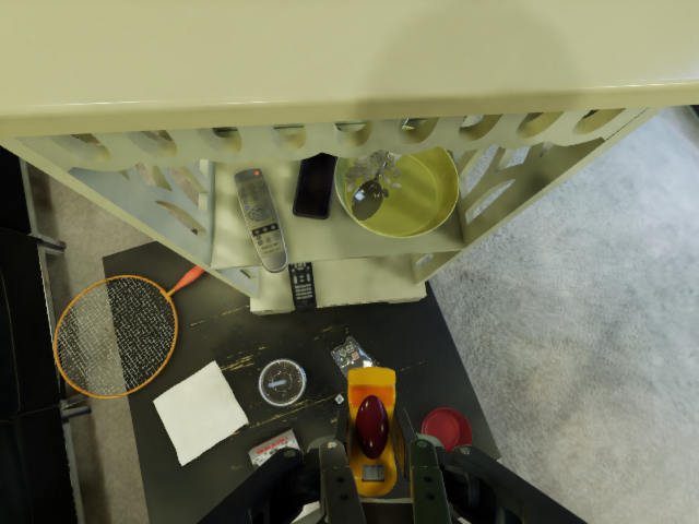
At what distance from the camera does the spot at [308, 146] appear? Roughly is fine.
21cm
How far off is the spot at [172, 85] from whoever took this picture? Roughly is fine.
14cm
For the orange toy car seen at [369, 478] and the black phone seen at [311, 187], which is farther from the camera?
the black phone
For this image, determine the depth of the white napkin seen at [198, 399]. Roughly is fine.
78cm
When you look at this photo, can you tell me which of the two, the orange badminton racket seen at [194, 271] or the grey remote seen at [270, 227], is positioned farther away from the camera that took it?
the orange badminton racket
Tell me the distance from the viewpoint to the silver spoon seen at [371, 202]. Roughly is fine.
49cm
